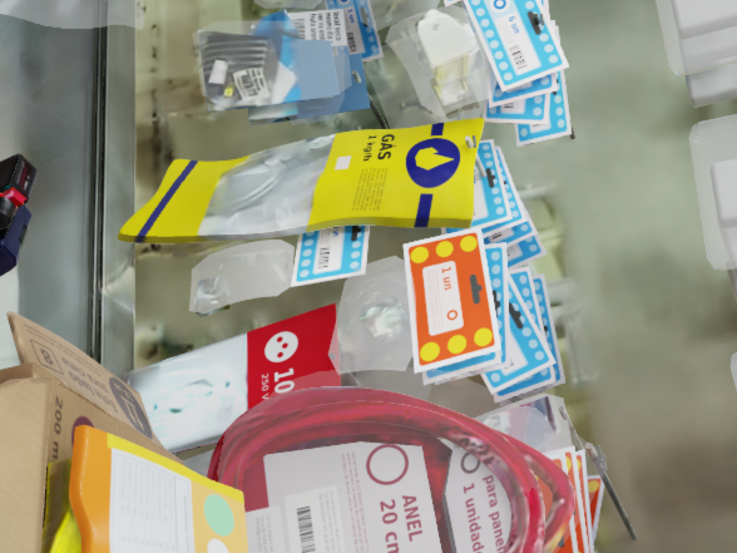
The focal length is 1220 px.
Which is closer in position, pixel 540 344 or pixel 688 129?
pixel 540 344

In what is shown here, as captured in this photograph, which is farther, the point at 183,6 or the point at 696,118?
the point at 183,6

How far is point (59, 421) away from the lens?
64.6 centimetres

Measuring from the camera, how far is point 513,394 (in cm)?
84.7

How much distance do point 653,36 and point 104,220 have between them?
478mm

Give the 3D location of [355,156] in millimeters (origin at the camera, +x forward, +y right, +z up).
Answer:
(863, -9, 84)

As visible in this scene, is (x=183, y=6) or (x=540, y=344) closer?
(x=540, y=344)

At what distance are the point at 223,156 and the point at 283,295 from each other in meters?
0.164

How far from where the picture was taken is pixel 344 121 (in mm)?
1097

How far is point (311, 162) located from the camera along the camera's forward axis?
87.4 centimetres

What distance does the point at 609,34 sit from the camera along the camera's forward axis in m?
1.043

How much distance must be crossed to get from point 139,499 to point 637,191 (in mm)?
514

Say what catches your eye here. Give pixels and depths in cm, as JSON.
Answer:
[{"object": "red pressure cooker seal", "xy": [359, 533], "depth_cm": 71.0}]

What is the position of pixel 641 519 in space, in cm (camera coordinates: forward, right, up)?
(86.0, 19.3, -17.2)

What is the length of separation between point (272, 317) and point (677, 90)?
0.378m

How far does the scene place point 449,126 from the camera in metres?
0.880

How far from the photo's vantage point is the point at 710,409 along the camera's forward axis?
87.8 cm

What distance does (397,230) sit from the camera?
102.9 cm
